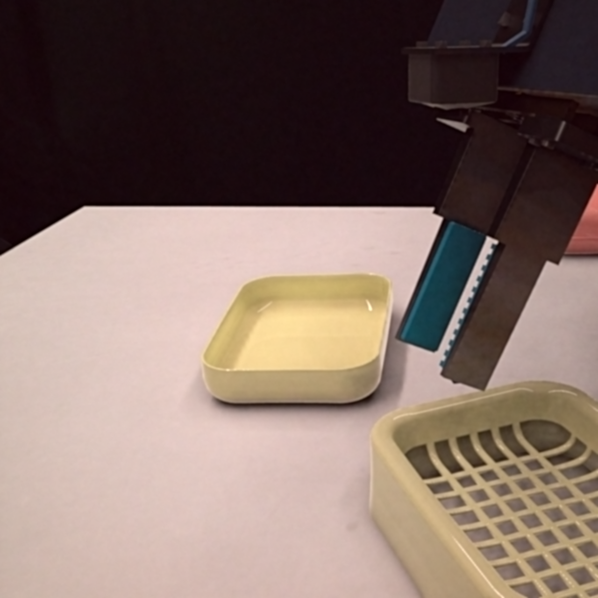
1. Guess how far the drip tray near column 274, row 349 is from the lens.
47.6 cm.
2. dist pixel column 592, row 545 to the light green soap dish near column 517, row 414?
5.7 cm.
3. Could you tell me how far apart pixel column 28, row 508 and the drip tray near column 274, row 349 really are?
15.7 cm.
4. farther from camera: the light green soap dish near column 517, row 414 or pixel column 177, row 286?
Pixel column 177, row 286.
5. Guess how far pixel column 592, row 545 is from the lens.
31.2 cm.
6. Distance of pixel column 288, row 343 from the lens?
48.2 cm.
